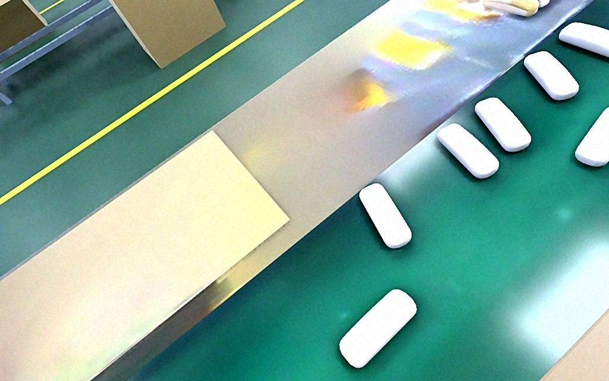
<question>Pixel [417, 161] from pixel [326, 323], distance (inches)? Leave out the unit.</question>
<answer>10.4</answer>
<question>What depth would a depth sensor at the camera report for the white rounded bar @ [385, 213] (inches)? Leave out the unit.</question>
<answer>18.3</answer>
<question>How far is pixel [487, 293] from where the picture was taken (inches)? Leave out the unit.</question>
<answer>15.7</answer>
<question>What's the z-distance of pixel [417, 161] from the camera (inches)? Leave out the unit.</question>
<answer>20.6</answer>
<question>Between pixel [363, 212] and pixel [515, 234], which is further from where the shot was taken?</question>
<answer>pixel [363, 212]</answer>
